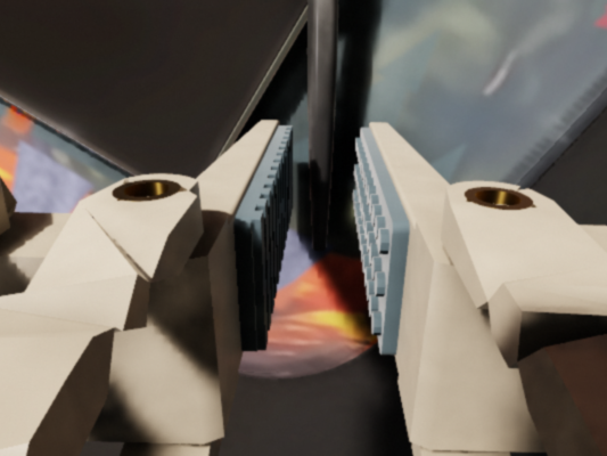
(1) Checking: how far is the dark grey rod @ 317,114 from my camera right now?
Solution: About 10 cm.
(2) distance the spot at pixel 49,149 and the dark grey rod @ 317,114
Solution: About 7 cm.
(3) Tell me if the spot at pixel 372,229 is farther away than the spot at pixel 523,159. Answer yes or no.
Solution: No.
(4) Let me know whether the spot at pixel 27,172 is farther from the camera than 6.7 cm. Answer yes or no.
Solution: Yes.
(5) In this picture, how far from the camera is the spot at pixel 238,157?
Solution: About 7 cm.
